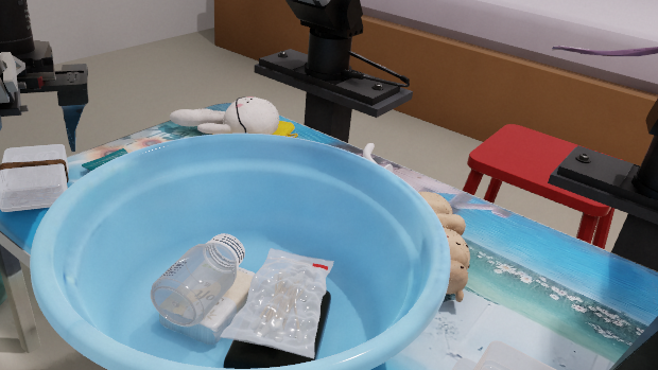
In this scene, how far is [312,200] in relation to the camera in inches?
18.44

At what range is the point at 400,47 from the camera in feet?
6.647

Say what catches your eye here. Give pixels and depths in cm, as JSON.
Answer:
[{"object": "clear plastic bottle", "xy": [207, 283], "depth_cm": 37.5}, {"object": "brown band", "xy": [37, 163], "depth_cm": 53.5}]

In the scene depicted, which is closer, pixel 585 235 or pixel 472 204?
pixel 472 204

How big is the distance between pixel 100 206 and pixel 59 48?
212.7 centimetres

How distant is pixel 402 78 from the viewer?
0.810 metres

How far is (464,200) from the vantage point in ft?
1.967

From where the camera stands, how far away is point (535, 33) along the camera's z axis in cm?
175.3

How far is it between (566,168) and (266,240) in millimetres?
358

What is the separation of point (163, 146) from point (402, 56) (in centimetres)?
170.2

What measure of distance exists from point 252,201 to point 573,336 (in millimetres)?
279

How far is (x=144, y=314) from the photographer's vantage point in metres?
0.409

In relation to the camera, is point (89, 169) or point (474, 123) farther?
point (474, 123)

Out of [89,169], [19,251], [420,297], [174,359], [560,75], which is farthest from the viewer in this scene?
[560,75]

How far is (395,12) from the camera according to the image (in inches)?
79.34

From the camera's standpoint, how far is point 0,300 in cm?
110.3

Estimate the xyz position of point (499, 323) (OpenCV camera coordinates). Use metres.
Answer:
(0.134, 0.110, 0.445)

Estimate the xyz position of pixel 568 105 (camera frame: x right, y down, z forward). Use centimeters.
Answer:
(74.0, -24.6, 175.0)
